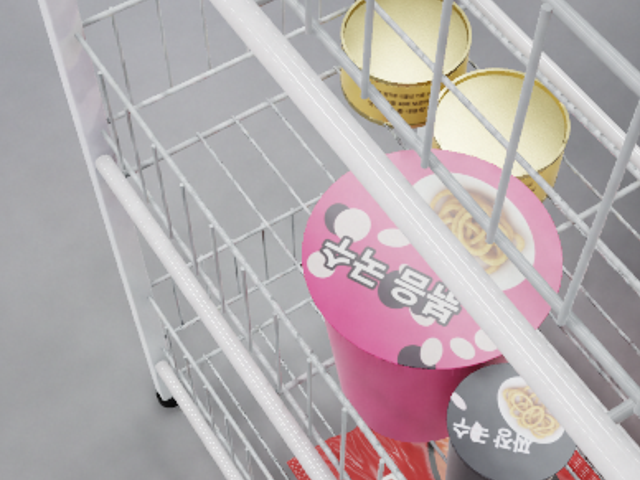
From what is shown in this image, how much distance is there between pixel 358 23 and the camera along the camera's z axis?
651 mm

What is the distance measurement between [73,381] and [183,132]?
0.903 feet

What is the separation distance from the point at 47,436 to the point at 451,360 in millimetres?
541

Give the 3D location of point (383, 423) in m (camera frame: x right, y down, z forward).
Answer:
(0.031, 0.088, 0.534)

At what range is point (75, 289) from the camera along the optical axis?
38.42 inches

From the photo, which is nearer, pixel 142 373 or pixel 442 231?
pixel 442 231

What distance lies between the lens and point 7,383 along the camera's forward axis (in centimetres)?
92.5

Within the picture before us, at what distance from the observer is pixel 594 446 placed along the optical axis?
261 millimetres

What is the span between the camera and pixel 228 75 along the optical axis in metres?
1.113

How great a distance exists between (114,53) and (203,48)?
0.293ft

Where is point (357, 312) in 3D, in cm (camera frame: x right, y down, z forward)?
(1.5, 3.0, 45.8)

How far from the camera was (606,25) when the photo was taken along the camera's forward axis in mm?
1149

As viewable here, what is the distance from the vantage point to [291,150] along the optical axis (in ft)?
3.479

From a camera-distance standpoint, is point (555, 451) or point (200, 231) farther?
point (200, 231)

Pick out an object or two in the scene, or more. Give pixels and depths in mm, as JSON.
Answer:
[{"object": "white wire rack", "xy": [583, 408], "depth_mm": 265}]

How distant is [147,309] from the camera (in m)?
0.786

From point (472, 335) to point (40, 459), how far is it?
1.770 feet

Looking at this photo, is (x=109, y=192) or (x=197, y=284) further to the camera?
(x=109, y=192)
